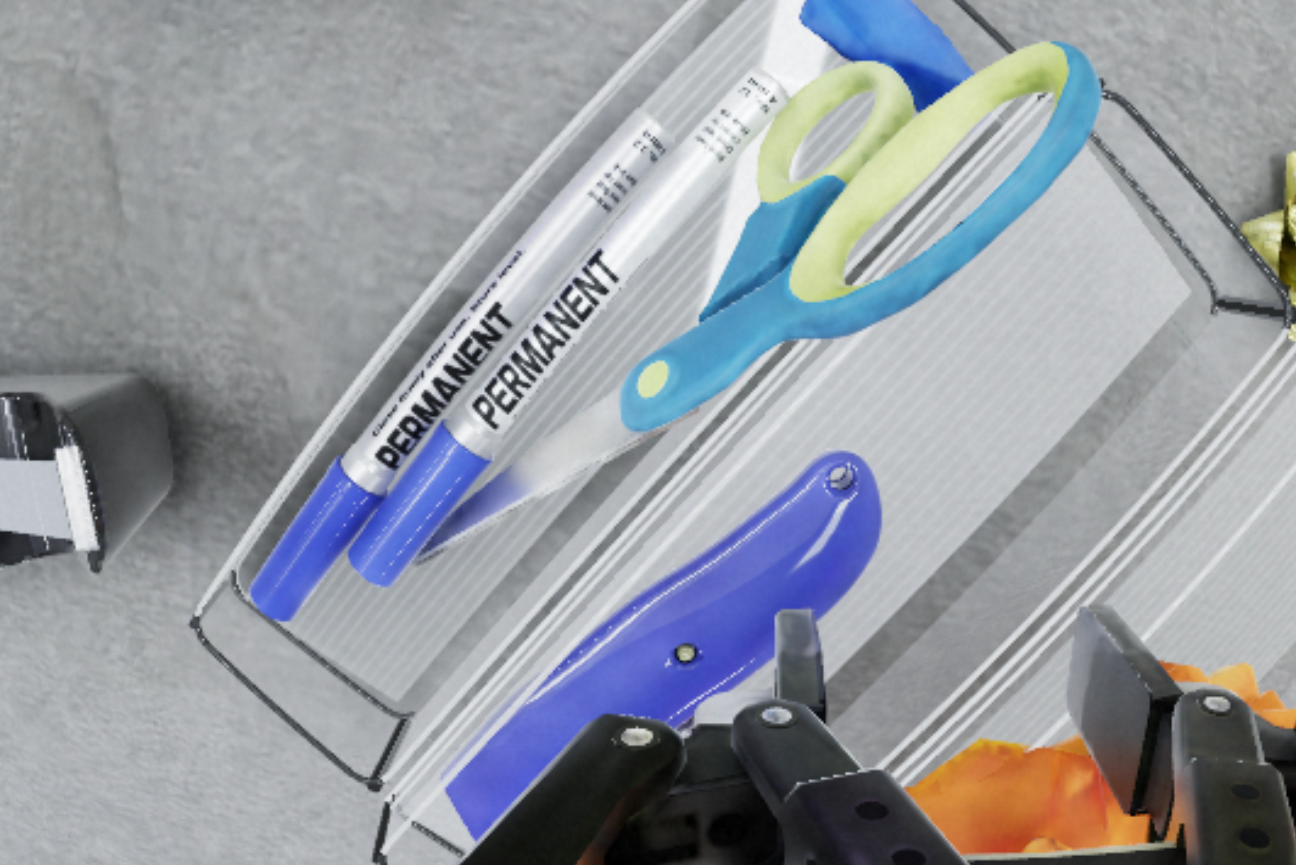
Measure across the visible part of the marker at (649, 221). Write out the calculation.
Actual size ~ 11.8 cm
Endpoints: (463, 444), (772, 76)
Size in the image = sqrt((772 - 463)**2 + (444 - 76)**2) = 481 px
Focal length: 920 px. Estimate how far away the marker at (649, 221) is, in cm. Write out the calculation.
Depth = focal length * actual size / size in the image = 920 * 11.8 / 481 = 22.6 cm
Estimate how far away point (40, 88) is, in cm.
20.1
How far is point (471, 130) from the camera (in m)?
0.226
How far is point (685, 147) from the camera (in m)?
0.214
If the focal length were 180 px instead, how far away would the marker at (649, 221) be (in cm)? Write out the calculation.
Depth = focal length * actual size / size in the image = 180 * 11.8 / 481 = 4.4 cm
